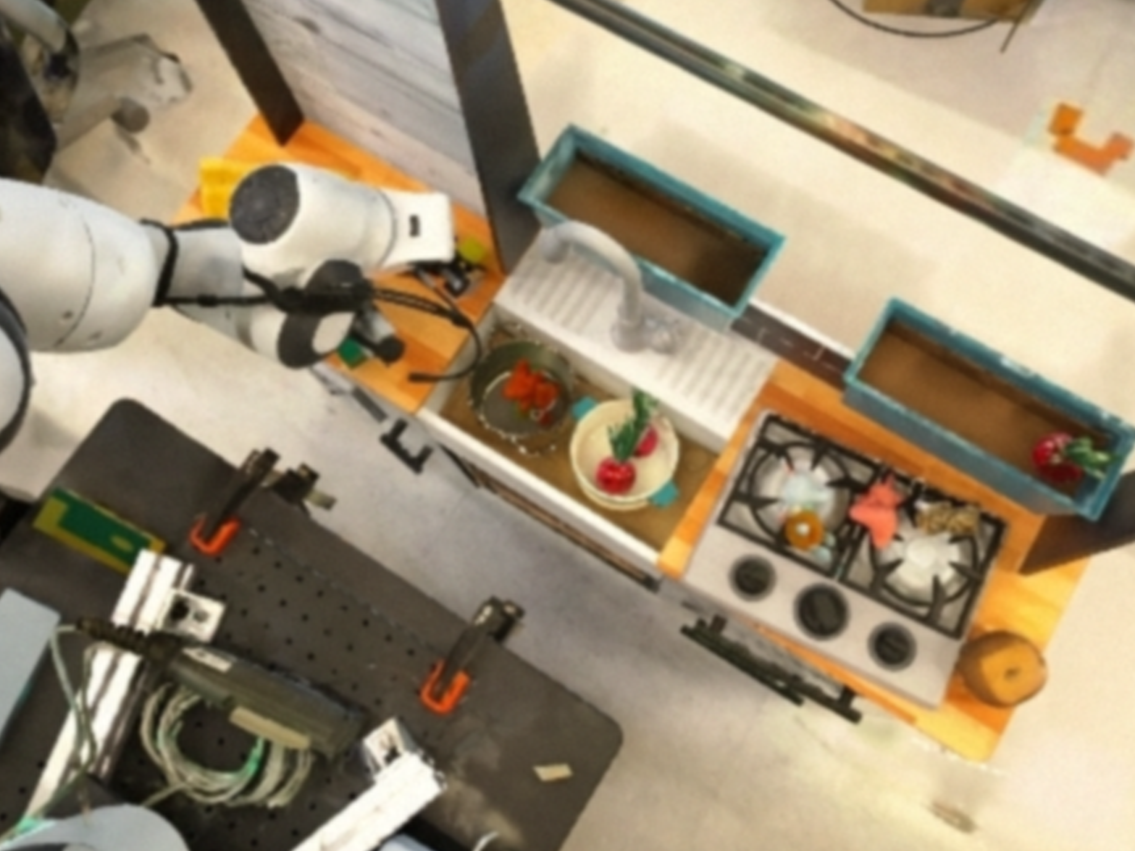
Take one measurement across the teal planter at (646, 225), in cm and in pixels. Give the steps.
Actual size ≈ 25.9 cm
Edges: (538, 165), (756, 287)
Size in the image = √((756 − 538)² + (287 − 165)²) = 250 px
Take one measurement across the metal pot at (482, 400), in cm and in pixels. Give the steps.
Actual size ≈ 13.5 cm
Edges: (496, 443), (546, 344)
Size in the image = √((546 − 496)² + (443 − 344)²) = 111 px
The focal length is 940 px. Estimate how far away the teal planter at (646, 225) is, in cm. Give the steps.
Distance from the camera = focal length × actual size ÷ size in the image = 940 × 25.9 ÷ 250 = 97.4 cm
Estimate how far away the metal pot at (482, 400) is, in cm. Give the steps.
Distance from the camera = focal length × actual size ÷ size in the image = 940 × 13.5 ÷ 111 = 114.3 cm
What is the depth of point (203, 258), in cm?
84.2
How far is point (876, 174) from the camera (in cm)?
178.8
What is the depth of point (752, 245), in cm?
97.0
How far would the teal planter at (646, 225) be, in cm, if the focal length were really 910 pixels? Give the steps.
Distance from the camera = focal length × actual size ÷ size in the image = 910 × 25.9 ÷ 250 = 94.3 cm
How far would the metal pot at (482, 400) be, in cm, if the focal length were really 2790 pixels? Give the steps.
Distance from the camera = focal length × actual size ÷ size in the image = 2790 × 13.5 ÷ 111 = 339.3 cm
